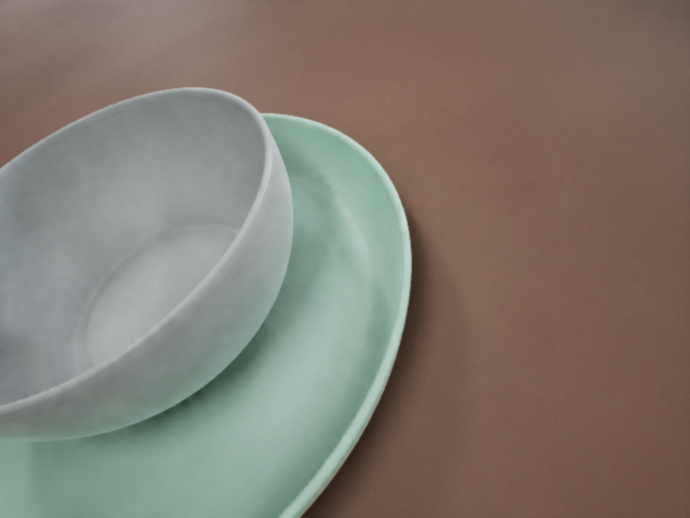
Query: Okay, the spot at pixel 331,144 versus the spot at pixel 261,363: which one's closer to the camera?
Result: the spot at pixel 261,363
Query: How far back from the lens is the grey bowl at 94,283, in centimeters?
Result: 17.7 centimetres
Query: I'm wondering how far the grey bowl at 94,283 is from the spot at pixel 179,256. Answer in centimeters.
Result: 3.6 centimetres
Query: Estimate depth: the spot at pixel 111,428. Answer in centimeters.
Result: 11.1 centimetres
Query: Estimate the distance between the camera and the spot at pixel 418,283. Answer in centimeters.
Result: 14.4 centimetres
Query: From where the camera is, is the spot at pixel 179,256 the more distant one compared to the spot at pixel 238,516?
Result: yes
